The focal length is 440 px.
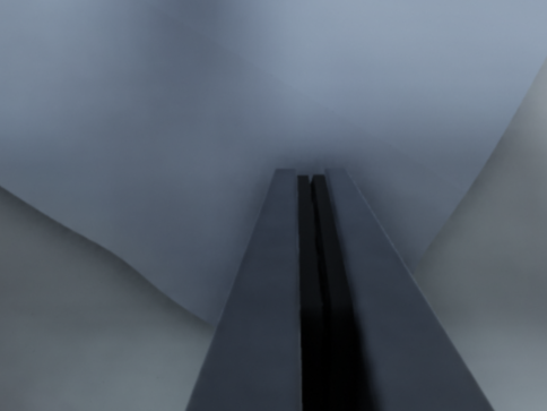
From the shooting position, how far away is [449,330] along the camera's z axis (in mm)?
85

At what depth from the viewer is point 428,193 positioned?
0.091 metres

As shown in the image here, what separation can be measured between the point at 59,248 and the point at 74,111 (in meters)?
0.029

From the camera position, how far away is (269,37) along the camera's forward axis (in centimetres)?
10.2

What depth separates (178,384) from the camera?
0.281ft

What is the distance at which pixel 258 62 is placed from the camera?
0.331 feet

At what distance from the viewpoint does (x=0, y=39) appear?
10.5 cm

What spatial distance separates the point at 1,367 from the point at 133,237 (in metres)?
0.036

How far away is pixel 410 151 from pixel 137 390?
7.4 centimetres

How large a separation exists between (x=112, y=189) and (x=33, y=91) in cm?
2.9

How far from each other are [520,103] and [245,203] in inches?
2.51

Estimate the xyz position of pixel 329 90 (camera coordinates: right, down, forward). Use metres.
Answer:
(0.013, -0.025, 0.098)

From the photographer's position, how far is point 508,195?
9.2 cm

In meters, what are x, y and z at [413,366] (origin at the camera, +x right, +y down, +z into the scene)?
(0.010, 0.011, 0.030)

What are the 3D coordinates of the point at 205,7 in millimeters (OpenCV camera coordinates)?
(-15, -44, 105)

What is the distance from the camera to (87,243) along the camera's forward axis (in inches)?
3.73

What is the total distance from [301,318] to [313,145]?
61 millimetres

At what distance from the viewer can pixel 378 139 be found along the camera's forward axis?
9.5cm
